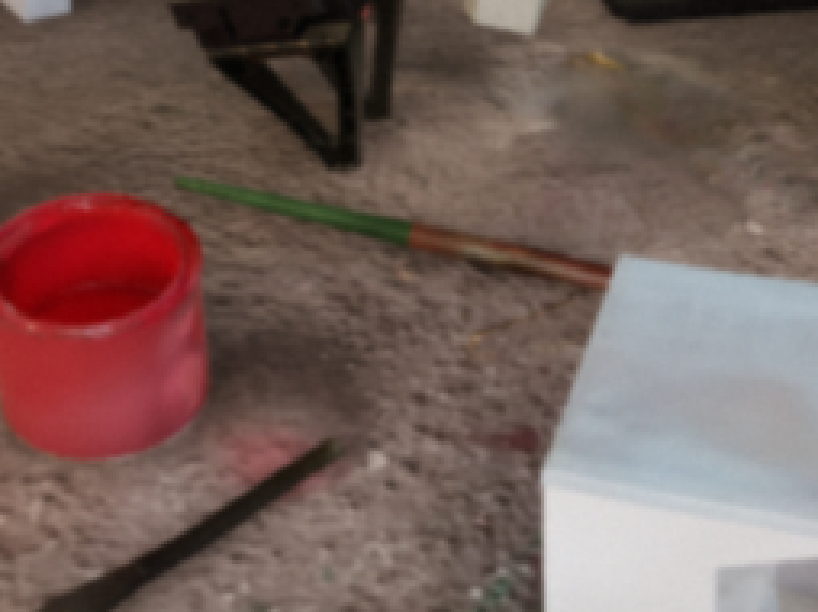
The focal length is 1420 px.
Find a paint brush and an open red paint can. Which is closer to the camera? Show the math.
Paint brush: at (394, 230), depth: about 65.0 cm
Open red paint can: at (136, 317), depth: about 50.5 cm
Depths: 50.5 < 65.0
Answer: open red paint can
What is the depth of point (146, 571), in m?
0.490
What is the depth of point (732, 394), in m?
0.370
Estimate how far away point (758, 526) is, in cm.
34.1
